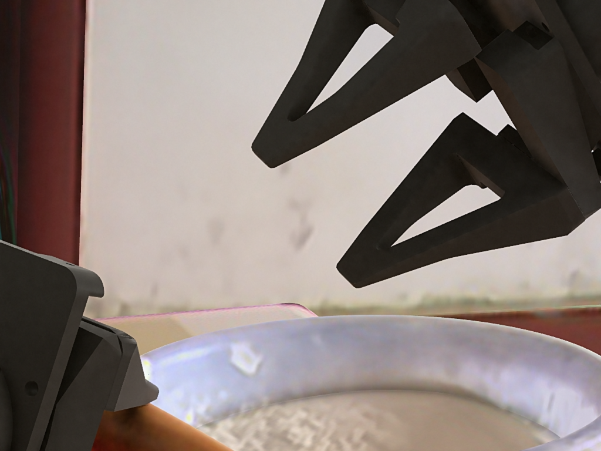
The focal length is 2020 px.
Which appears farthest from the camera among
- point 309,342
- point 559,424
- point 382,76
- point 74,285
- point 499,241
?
point 309,342

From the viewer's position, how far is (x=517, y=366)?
0.97m

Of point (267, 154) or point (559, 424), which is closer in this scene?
point (267, 154)

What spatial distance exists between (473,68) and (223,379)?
1.071 ft

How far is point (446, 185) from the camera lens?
2.334 ft

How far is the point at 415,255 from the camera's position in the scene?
678mm

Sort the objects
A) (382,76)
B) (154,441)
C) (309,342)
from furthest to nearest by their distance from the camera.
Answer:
(309,342)
(382,76)
(154,441)

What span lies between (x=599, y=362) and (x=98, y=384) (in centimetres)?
44.7

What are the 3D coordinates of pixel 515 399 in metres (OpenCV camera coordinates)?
(0.103, 0.083, 0.966)

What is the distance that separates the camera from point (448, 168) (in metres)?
0.71

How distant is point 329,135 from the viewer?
25.28 inches

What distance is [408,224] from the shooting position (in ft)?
2.30

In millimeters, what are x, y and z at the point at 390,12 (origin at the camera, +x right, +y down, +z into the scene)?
(29, -68, 650)

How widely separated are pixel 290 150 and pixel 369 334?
36.6 cm

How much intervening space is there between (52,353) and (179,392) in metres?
0.46

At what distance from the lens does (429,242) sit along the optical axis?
0.68m

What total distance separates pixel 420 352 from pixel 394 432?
2.37 inches

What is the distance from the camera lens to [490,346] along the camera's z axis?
97.8 centimetres

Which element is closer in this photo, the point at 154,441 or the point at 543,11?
the point at 154,441

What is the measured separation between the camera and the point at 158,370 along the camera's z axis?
0.94 meters

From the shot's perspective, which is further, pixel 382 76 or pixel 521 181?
pixel 521 181

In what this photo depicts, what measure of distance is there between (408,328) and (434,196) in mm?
296

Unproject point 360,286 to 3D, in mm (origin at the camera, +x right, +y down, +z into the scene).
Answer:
(20, 21, 683)
